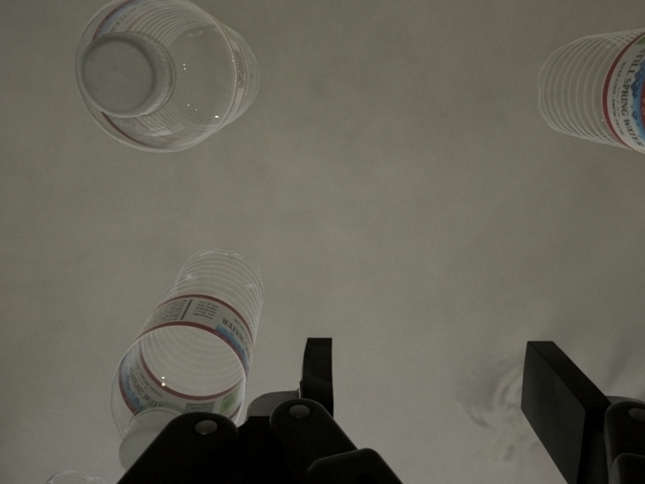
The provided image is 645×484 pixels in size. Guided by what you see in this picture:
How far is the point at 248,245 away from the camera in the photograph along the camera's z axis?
0.411 metres

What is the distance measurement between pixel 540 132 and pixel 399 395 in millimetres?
218

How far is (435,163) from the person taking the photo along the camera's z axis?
398 millimetres

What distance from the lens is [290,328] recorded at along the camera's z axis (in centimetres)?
42.9

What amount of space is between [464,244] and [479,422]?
14.7 centimetres

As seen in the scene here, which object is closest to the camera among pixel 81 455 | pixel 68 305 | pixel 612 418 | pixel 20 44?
pixel 612 418

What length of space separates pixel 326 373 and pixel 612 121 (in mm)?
226

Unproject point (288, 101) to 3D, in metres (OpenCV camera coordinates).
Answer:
(-0.023, -0.093, 0.384)

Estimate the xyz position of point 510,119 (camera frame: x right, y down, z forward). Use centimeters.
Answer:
(12.6, -8.2, 39.2)

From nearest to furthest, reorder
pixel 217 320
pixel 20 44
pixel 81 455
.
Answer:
pixel 217 320
pixel 20 44
pixel 81 455

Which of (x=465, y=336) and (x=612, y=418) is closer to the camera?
(x=612, y=418)

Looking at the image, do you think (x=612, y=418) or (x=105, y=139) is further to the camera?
(x=105, y=139)

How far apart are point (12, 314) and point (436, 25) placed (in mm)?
359

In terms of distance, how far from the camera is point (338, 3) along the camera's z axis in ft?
1.209

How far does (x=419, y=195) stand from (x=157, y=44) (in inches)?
9.51

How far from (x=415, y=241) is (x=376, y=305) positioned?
55mm

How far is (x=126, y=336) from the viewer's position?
1.402ft

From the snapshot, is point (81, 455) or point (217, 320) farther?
point (81, 455)

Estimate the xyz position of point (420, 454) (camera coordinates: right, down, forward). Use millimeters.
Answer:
(78, 169, 462)

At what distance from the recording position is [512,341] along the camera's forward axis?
43.7 cm

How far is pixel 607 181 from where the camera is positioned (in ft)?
1.328

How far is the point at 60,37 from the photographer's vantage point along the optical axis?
14.54 inches

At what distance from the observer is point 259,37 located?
37.3 centimetres
